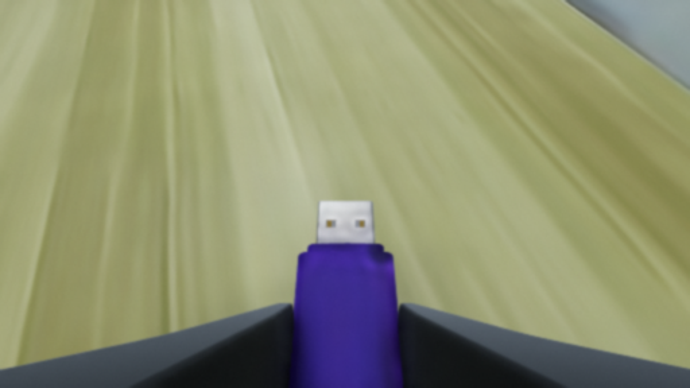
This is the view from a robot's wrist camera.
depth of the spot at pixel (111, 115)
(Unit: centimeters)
The spot at pixel (111, 115) sits about 17.0 cm away.

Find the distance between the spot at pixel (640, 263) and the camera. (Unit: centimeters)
About 12.4 cm.

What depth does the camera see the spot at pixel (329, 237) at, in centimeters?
About 8.0 cm.

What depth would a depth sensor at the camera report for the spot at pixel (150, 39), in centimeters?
Around 20.9 cm.

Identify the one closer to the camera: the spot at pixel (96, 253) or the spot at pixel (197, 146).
The spot at pixel (96, 253).

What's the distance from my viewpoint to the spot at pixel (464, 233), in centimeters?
Looks like 13.1 cm.

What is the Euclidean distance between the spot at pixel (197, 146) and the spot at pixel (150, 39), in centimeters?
Looks like 9.1 cm.

